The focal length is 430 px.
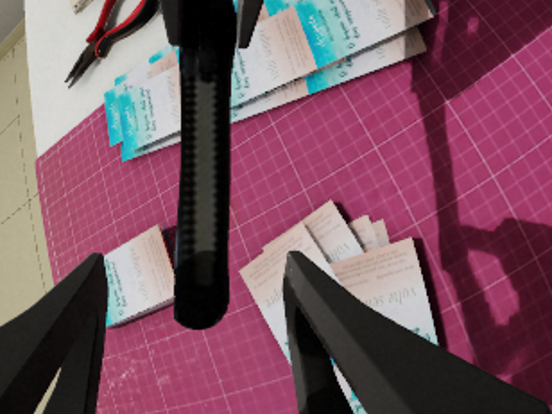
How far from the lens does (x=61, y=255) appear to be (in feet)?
1.127

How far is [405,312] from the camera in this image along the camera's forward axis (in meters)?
0.217

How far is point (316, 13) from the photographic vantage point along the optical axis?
25.6 cm

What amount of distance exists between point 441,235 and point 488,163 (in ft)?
0.151

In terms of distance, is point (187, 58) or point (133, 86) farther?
point (133, 86)

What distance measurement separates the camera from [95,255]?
9.9 cm

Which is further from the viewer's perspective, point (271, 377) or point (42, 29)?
point (42, 29)

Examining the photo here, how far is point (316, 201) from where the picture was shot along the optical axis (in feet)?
0.842

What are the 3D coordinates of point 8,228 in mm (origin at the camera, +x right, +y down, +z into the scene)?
(-1151, 135, 1615)

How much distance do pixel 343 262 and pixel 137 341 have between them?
0.540ft

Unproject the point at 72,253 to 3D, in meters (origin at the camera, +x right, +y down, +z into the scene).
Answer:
(-0.171, 0.045, 0.338)

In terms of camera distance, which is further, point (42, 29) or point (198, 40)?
point (42, 29)

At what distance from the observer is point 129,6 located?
1.174 ft

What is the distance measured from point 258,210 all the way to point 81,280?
0.190 metres

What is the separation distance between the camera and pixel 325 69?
25.5cm

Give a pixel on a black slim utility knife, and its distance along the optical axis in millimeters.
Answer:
[203, 47], 130 millimeters

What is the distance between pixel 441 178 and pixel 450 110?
3.9cm

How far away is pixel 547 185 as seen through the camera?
20.1 cm
